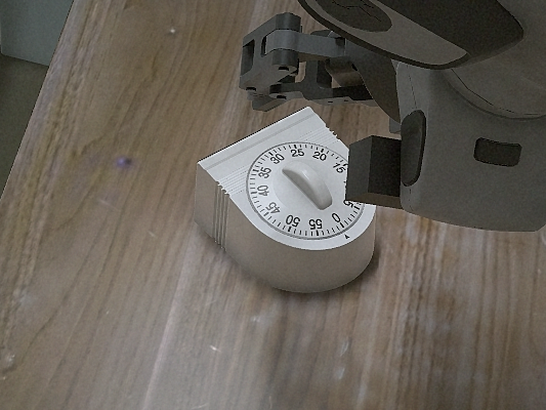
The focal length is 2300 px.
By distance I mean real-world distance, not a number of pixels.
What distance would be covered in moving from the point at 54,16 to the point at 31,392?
145.8cm

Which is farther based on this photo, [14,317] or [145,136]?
[145,136]

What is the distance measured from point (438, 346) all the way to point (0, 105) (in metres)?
1.462

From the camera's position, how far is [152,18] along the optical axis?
4.559 feet

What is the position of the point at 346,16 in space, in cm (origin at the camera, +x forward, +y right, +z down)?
(88.9, 2.9, -7.3)

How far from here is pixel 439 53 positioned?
0.891 metres

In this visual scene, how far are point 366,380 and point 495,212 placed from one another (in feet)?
0.785

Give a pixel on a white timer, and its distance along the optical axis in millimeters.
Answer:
(305, 211), 1224 millimeters

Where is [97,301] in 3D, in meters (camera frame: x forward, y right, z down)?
(1.224, -0.093, 0.051)

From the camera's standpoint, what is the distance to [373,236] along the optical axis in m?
1.247

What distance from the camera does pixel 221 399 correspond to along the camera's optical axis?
1180mm

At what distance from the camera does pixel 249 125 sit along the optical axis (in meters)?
1.327

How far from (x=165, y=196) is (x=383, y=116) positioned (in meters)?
0.144

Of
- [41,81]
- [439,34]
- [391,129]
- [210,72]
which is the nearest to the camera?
[439,34]

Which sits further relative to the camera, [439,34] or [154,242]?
[154,242]

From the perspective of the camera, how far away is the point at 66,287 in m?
1.230

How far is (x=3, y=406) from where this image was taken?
1170 millimetres

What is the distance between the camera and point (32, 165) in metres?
1.295
